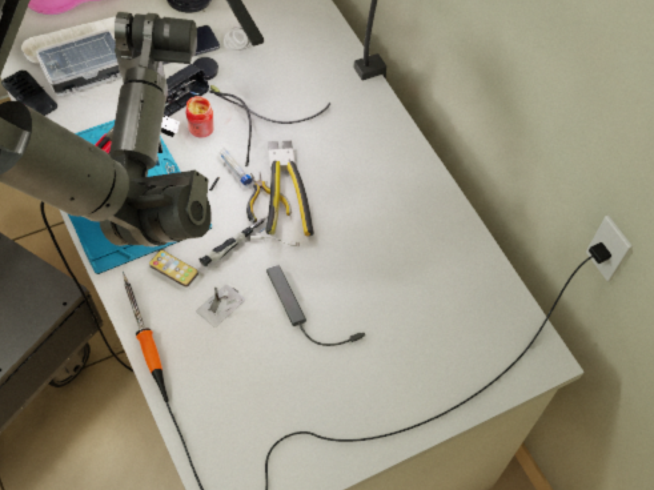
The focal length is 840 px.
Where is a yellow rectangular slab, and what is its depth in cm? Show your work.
Position in the image: (185, 278)
Edges: (153, 257), (193, 279)
Apparent size = √((193 - 153)² + (279 - 257)²) = 46 px
Physical size ≈ 8.8 cm
Depth = focal length × physical size / apparent size = 840 × 8.8 / 46 = 160.7 cm
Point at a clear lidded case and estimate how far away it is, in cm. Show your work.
Position in the image: (60, 65)
Edges: (73, 38), (87, 87)
Apparent size = √((87 - 73)² + (87 - 38)²) = 51 px
Physical size ≈ 10.2 cm
Depth = focal length × physical size / apparent size = 840 × 10.2 / 51 = 168.0 cm
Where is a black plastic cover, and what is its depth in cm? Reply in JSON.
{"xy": [23, 79], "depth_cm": 171.8}
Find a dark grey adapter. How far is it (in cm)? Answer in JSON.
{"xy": [289, 298], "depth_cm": 154.3}
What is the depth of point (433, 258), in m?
1.630
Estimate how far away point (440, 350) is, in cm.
154.1
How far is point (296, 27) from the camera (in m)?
1.872
